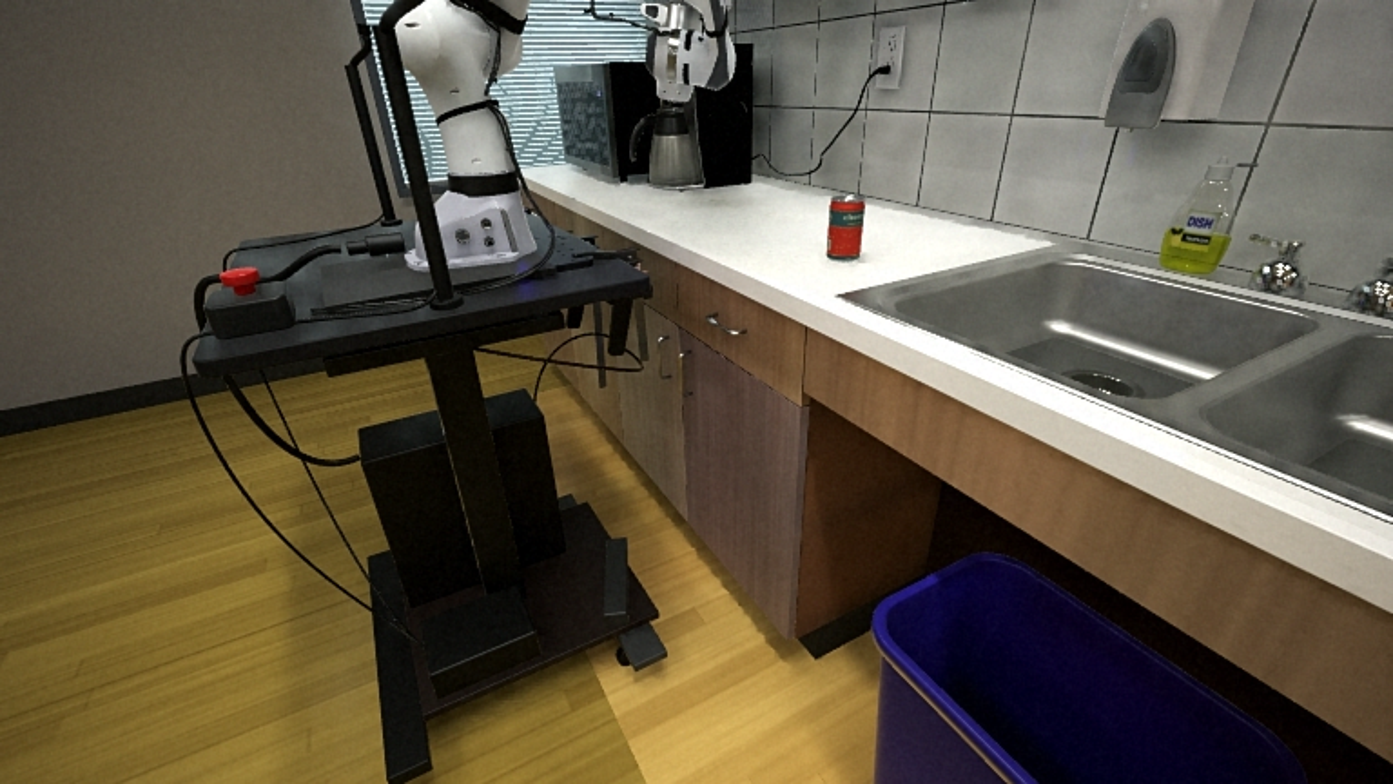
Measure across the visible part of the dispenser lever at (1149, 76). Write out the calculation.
Physical span ≈ 7.3 cm
Endpoints: (1121, 67), (1171, 84)
Span in pixels = sqrt((1171 - 1121)^2 + (84 - 67)^2) = 53 px
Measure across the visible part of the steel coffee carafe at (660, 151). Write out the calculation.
Physical span ≈ 19.9 cm
Endpoints: (653, 114), (668, 186)
Span in pixels = sqrt((668 - 653)^2 + (186 - 114)^2) = 74 px
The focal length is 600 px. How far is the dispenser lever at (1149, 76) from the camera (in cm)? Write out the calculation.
Depth = focal length * physical span / span in pixels = 600 * 7.3 / 53 = 82.6 cm
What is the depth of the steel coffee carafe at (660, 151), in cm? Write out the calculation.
Depth = focal length * physical span / span in pixels = 600 * 19.9 / 74 = 161.4 cm
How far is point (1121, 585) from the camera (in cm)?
57.9
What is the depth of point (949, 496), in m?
1.274
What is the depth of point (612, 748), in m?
1.157
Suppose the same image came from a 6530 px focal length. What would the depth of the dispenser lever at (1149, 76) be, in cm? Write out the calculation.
Depth = focal length * physical span / span in pixels = 6530 * 7.3 / 53 = 899.4 cm
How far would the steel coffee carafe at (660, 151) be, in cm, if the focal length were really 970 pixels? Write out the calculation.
Depth = focal length * physical span / span in pixels = 970 * 19.9 / 74 = 260.9 cm
